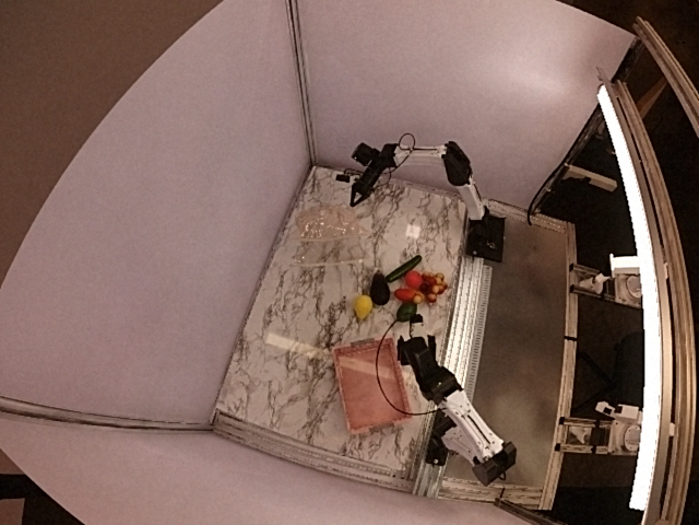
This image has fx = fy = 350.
distance from camera to the spot at (484, 448) (feet): 2
camera depth of the dark purple eggplant @ (383, 292) (feet): 4
farther of the clear plastic container @ (322, 230) and the green cucumber @ (398, 273): green cucumber
